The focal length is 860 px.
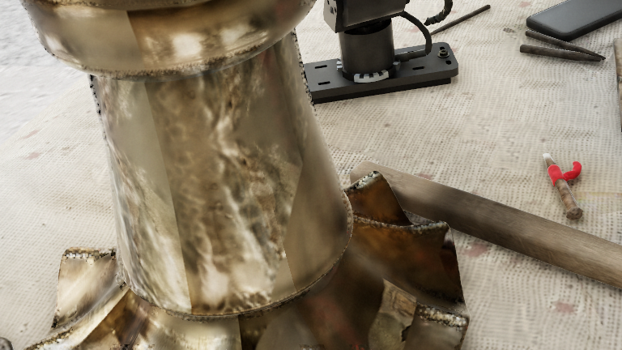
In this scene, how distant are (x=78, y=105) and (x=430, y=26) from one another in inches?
17.99

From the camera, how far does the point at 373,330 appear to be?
63.6cm

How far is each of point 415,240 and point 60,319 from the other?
0.311 m

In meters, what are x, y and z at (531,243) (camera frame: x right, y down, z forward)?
(0.185, 0.057, 0.723)

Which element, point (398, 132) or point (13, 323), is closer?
point (13, 323)

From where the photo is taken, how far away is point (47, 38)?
19.88 inches

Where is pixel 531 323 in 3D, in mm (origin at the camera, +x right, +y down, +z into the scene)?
(173, 116, 675)

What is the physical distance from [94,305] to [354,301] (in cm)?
22.8

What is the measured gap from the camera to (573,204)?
2.517 feet

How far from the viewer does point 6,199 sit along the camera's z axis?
0.916 m

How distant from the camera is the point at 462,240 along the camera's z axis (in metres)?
0.766

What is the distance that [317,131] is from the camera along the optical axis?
60.3cm

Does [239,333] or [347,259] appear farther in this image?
[347,259]

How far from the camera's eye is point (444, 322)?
63.8 centimetres

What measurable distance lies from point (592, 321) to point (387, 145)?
12.10 inches

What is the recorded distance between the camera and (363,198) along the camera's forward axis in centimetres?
77.4

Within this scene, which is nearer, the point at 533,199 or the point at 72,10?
the point at 72,10
